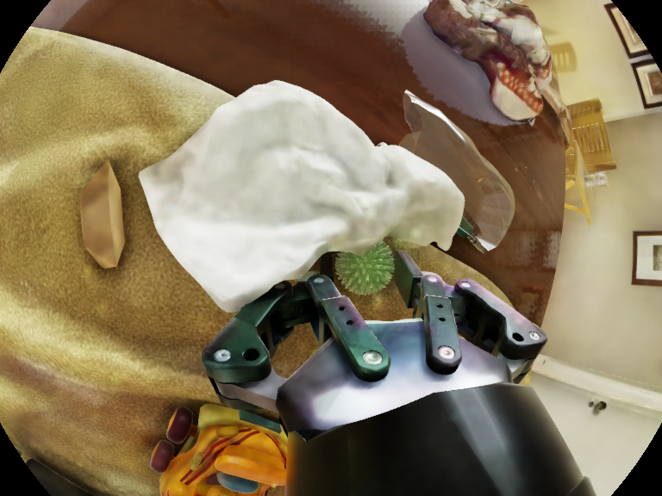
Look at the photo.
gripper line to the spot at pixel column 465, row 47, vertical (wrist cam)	Up: 21.6 cm
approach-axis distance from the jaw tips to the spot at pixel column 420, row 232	1.3 cm
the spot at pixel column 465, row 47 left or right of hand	Right
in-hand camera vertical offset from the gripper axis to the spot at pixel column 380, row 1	Up: 26.0 cm
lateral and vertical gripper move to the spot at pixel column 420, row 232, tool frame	Right: 4.4 cm / up: 1.6 cm
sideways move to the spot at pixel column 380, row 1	Right: 4.0 cm
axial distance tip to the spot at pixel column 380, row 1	13.5 cm
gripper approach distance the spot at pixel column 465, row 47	13.6 cm
